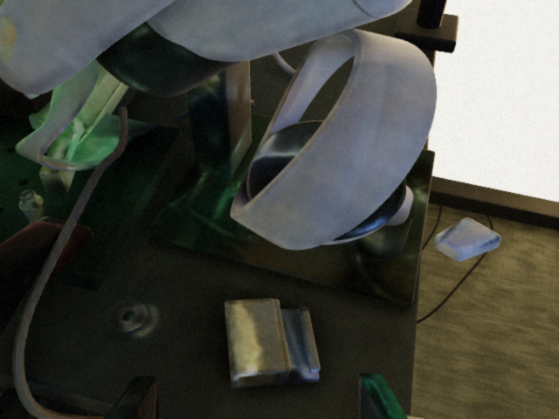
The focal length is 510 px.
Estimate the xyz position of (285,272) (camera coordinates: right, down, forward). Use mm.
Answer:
(3, 35, 284)

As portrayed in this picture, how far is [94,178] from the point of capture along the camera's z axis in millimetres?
282

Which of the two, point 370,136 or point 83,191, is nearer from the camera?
point 370,136

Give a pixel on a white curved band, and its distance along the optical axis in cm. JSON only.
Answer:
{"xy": [322, 186], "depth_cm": 16.7}

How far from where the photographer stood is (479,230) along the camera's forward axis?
9.85 inches

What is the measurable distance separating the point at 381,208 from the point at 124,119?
0.18 m

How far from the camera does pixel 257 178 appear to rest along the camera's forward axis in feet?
0.71

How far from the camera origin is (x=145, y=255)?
0.29 meters

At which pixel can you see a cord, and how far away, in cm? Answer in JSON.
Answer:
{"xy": [18, 373], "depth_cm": 23.1}

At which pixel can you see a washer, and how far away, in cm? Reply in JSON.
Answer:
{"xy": [126, 327], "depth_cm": 25.8}

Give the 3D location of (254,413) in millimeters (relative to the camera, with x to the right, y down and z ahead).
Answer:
(-11, 92, 232)

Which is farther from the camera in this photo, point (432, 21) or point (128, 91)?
point (432, 21)

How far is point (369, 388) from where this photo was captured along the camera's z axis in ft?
0.48

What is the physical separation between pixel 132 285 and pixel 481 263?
4.032 ft

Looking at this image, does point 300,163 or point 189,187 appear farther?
point 189,187

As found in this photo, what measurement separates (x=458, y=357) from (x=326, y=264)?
983mm

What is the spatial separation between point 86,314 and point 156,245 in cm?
5.6

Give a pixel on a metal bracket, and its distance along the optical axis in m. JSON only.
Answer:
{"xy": [268, 337], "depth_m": 0.244}

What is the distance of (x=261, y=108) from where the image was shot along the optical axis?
0.40m

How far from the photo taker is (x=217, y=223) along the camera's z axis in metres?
0.31

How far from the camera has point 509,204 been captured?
142.9 centimetres
